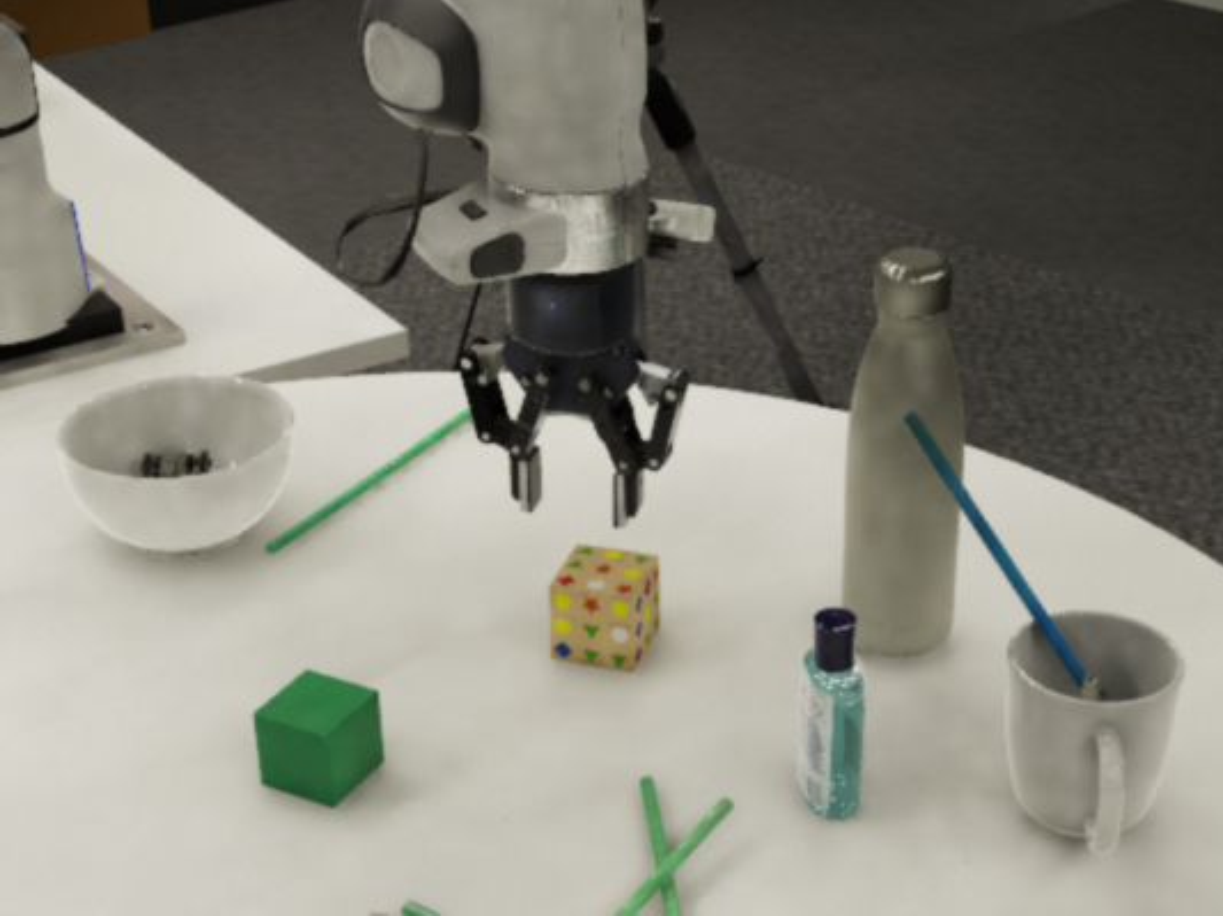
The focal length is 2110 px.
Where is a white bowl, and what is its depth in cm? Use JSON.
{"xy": [104, 446], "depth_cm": 143.2}
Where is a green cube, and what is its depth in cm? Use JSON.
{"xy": [304, 722], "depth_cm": 114.4}
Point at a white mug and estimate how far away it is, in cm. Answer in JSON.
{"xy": [1081, 751], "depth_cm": 109.3}
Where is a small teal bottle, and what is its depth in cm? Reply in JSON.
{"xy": [820, 763], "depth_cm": 113.4}
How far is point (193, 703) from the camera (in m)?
1.25
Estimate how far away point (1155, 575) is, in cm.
138.4
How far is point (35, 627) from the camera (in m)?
1.32
